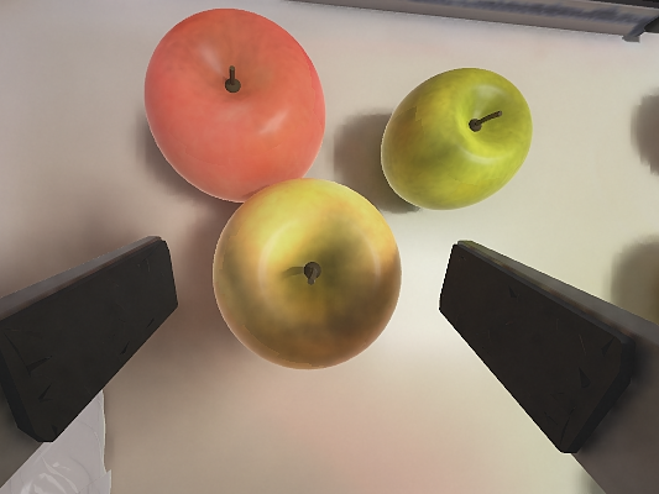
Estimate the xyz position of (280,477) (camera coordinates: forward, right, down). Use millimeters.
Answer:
(131, -29, 126)

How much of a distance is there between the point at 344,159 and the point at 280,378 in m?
0.135

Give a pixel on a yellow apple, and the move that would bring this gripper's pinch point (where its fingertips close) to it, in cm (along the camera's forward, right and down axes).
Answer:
(289, 306), offset (-0.4, -0.5, 0.9)

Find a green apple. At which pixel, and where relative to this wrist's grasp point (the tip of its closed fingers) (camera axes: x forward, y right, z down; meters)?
[455,110], offset (0.027, 0.058, -0.065)

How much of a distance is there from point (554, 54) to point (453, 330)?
0.206 m

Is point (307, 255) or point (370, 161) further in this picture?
point (370, 161)

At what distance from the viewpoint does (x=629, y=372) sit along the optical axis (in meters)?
0.039

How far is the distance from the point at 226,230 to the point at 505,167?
11.4 cm

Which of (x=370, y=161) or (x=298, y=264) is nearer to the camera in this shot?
(x=298, y=264)

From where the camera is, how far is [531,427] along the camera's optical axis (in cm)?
16.1

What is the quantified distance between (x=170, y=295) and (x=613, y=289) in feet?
0.846

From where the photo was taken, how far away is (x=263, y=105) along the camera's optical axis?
83mm

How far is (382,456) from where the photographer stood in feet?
0.468

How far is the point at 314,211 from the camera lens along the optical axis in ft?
0.252

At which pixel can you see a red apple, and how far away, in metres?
(240,143), 0.083 metres

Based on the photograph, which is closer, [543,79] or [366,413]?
[366,413]

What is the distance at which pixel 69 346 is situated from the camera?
0.040m

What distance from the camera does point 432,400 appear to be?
0.495 ft

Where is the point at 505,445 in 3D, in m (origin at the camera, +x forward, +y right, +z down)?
(0.157, 0.101, 0.118)

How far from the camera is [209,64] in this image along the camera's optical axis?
3.35 inches
